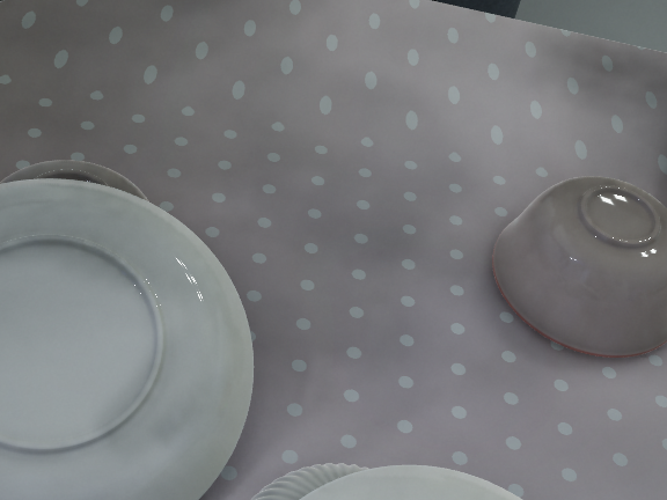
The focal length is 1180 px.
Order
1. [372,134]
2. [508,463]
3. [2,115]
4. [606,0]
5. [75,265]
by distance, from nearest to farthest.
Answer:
[75,265]
[508,463]
[2,115]
[372,134]
[606,0]

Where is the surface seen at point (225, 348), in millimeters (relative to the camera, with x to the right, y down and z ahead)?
(-55, 50, 601)

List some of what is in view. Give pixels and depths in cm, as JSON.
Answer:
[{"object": "pinkish-grey bowl", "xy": [570, 239], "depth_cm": 70.1}]

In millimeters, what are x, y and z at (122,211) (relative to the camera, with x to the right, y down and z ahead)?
(-111, -20, 619)

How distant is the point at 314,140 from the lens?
0.805m

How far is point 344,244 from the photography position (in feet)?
2.437

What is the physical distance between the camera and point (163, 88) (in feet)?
2.674

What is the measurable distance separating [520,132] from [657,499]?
30.1 cm

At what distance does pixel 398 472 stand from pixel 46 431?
0.167m

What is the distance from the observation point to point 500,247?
0.750m

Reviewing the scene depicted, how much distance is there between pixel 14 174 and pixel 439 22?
1.297 ft

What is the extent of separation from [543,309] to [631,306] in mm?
51

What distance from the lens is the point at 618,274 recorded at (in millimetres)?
691

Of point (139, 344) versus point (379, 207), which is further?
point (379, 207)

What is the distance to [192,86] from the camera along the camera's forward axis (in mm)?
822

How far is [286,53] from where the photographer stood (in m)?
0.865

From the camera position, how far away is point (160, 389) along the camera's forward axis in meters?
0.577

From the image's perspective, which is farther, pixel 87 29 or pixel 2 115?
pixel 87 29
